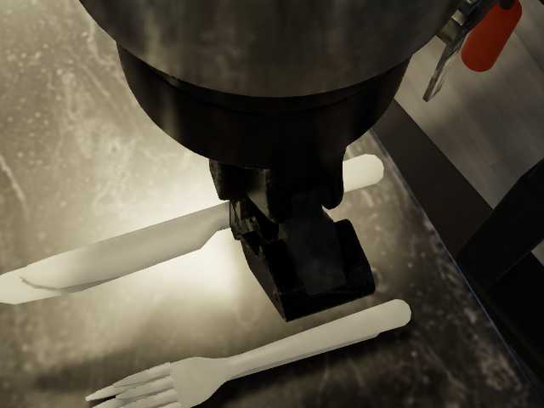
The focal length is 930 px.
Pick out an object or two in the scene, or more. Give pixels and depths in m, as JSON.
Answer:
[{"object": "disposable fork", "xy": [202, 376], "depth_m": 0.416}]

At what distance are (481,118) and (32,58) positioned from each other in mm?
991

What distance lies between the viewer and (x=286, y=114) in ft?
0.65

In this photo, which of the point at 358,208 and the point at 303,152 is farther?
the point at 358,208

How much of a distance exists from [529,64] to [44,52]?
3.465 ft

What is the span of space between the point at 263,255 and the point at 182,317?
0.18 metres

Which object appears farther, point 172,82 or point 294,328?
point 294,328

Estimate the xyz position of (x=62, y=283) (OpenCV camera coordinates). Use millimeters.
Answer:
(-79, 30, 349)

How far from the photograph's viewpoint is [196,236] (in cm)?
35.5

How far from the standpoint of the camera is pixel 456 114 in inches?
53.79

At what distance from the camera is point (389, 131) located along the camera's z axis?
1.24 meters

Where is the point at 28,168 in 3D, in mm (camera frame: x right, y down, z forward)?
(-119, -17, 455)

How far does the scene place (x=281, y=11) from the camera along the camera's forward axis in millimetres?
145

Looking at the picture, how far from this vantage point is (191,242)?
13.96 inches

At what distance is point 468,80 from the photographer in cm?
138.4

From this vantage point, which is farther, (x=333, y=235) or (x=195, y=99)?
(x=333, y=235)

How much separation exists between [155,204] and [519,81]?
1043 millimetres

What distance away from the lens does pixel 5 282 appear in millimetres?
352
